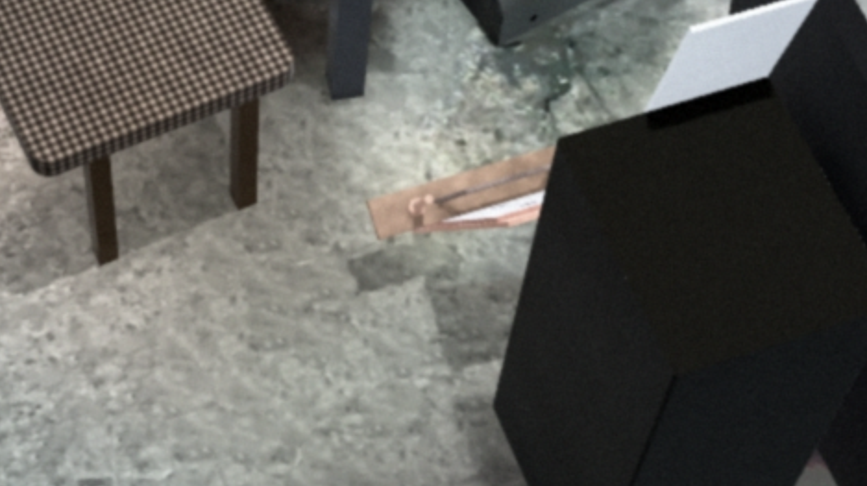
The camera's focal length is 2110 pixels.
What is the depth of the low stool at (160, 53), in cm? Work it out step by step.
Actual span ≈ 31.9 cm
Edge pixels: (11, 126), (264, 3)
Span in pixels = sqrt((264 - 11)^2 + (126 - 3)^2) = 281 px
Distance from the camera = focal length * actual span / span in pixels = 2110 * 31.9 / 281 = 239.5 cm
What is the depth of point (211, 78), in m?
2.318
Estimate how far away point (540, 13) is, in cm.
273.2
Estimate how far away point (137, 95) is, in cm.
230.5
